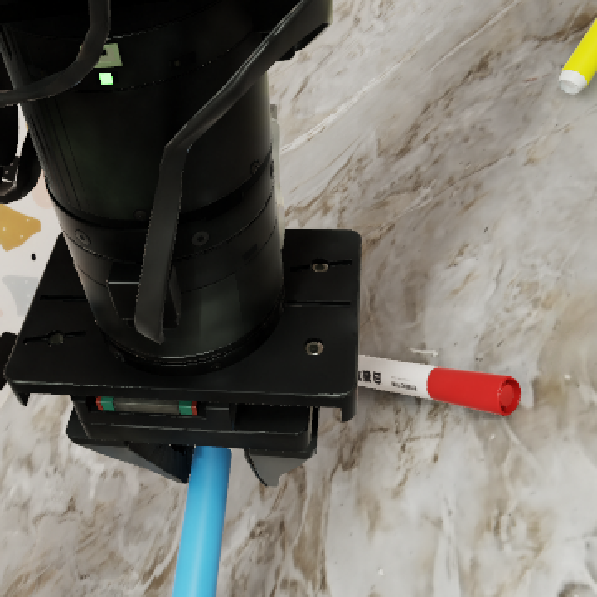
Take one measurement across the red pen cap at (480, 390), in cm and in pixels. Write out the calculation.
Physical span ≈ 4.0 cm
Edge pixels: (428, 380), (520, 398)
Apparent span = √((520 − 428)² + (398 − 380)²) = 94 px
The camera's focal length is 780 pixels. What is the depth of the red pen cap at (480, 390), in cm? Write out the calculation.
Depth = focal length × physical span ÷ apparent span = 780 × 4.0 ÷ 94 = 33.2 cm
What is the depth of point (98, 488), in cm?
51.8
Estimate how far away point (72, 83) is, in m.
0.139
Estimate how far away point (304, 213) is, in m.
0.527
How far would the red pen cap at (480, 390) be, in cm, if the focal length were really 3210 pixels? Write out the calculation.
Depth = focal length × physical span ÷ apparent span = 3210 × 4.0 ÷ 94 = 136.6 cm
